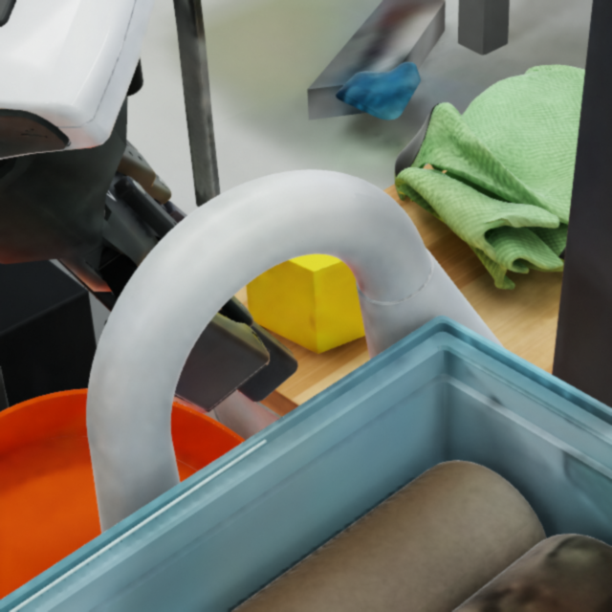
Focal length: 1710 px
Depth comparison of the surface at [142, 174] and the faucet at [232, 248]: the farther is the surface at [142, 174].
Of the surface at [199, 468] and the surface at [465, 42], the camera is closer to the surface at [199, 468].
The direct distance between the surface at [575, 125] and the surface at [329, 295] works out to 14.8 cm.
